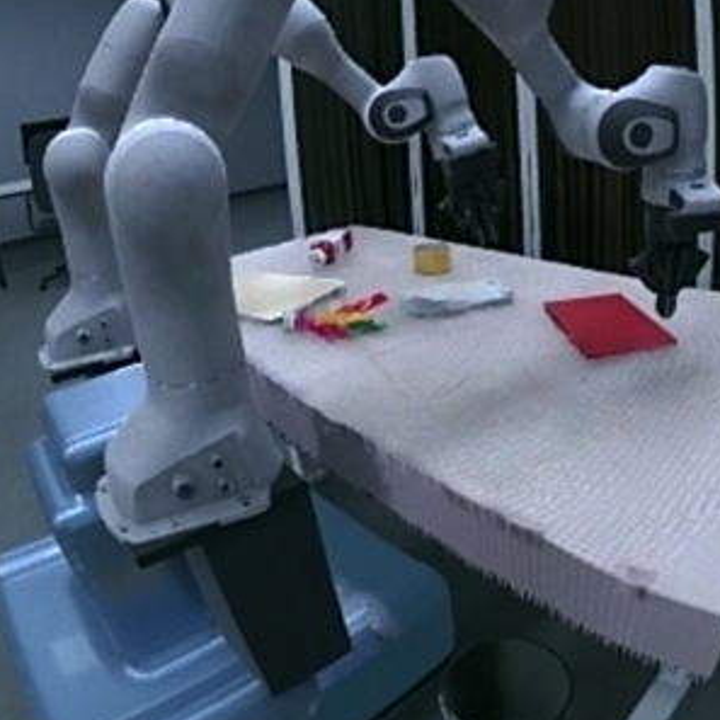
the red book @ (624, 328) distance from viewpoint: 85cm.
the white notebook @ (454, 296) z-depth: 108cm.
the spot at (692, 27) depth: 103cm.
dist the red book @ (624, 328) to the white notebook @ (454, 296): 34cm.
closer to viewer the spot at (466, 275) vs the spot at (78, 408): The spot at (78, 408).
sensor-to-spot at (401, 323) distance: 102cm.
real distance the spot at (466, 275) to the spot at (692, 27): 83cm.
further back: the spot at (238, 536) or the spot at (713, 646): The spot at (238, 536).
